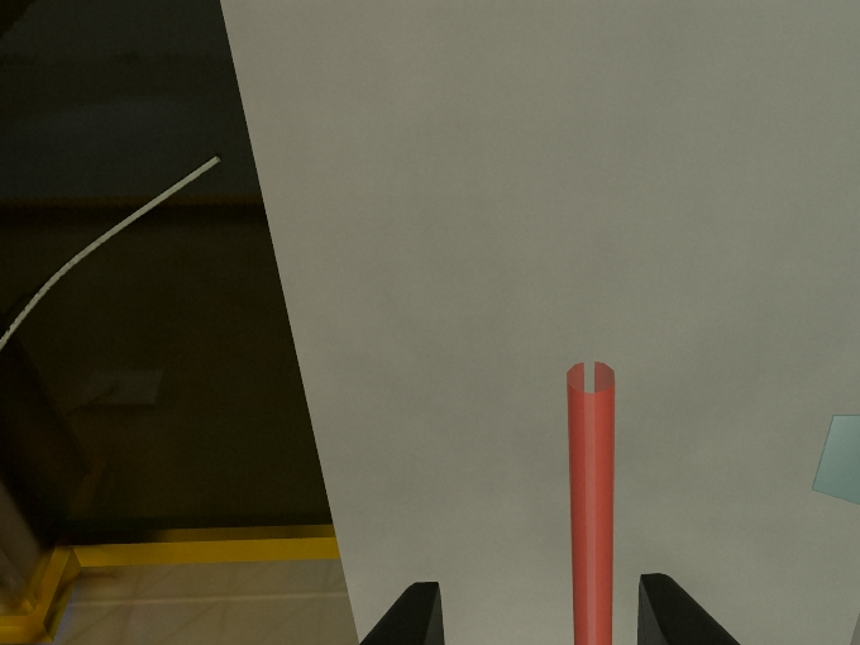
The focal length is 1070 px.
<question>relative position of the spot at (621, 323) wrt fingertips in gripper coords</question>
<answer>1.0 centimetres right, 2.8 centimetres up, 1.6 centimetres forward.</answer>
<question>Is the gripper pointing at the spot at (830, 161) tightly enough, meaning within 3 centimetres? (yes/no)</question>
<answer>No.</answer>
<question>how much to move the arm left or right and up or down so it lines up with the spot at (415, 462)</question>
<answer>1.5 centimetres left, 0.8 centimetres up.</answer>
